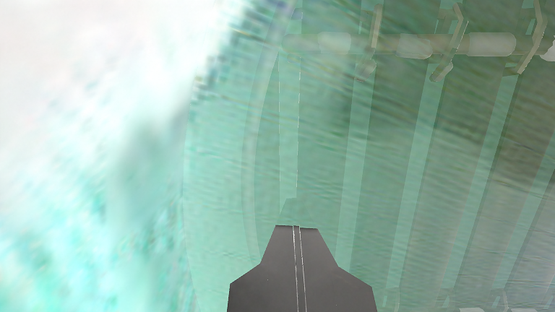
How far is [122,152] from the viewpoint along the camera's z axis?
0.229ft

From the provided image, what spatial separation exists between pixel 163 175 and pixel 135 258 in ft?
0.054

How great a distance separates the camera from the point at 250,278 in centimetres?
7.7

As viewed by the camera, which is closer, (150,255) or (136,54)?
(136,54)

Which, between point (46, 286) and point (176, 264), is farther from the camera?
point (176, 264)

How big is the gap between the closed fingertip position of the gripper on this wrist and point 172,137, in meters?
0.040

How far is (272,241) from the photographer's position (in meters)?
0.088

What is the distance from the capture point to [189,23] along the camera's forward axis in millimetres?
69

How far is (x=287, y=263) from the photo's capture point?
81 mm

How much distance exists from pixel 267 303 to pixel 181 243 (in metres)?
0.033

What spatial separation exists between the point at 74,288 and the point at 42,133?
0.030 meters

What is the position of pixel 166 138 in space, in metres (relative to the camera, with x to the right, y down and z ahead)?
(-0.020, -0.003, 0.080)

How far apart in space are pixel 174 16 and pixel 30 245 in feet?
0.122

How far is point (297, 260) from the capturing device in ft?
0.268

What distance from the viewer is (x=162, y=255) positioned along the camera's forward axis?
92 millimetres

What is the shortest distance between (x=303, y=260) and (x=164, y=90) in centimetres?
3.9

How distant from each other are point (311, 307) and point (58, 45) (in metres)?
0.052

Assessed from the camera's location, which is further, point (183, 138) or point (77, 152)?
point (183, 138)

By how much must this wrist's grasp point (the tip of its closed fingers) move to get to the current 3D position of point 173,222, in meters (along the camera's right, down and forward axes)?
(-0.025, 0.003, -0.019)

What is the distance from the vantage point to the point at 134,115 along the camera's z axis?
6.9 cm

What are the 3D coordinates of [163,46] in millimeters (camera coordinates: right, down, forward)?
(-17, -16, 66)

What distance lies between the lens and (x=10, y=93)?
0.154 feet

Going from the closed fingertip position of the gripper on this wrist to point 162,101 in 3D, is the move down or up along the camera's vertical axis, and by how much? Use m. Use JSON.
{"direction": "up", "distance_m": 0.020}

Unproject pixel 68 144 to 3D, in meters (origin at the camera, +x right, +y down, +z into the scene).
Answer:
(-0.027, -0.001, 0.059)
